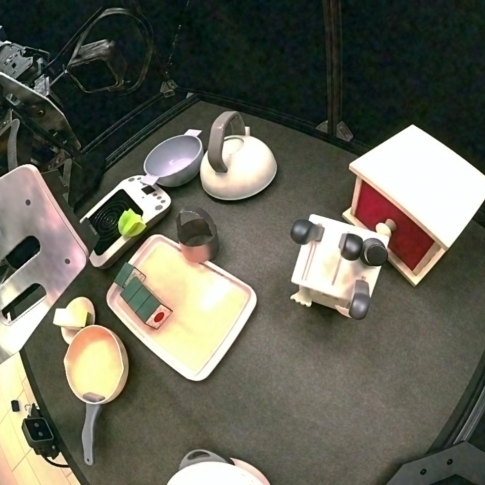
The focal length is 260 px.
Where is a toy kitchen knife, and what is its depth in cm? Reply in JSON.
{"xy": [348, 241], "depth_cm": 16.3}
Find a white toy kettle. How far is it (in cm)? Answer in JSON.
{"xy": [246, 176], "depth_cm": 39.6}
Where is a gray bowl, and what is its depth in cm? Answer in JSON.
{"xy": [180, 149], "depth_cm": 51.2}
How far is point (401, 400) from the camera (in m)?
0.237
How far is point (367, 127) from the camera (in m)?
0.405
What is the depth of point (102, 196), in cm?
52.1
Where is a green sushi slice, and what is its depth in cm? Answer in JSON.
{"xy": [137, 301], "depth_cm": 32.4}
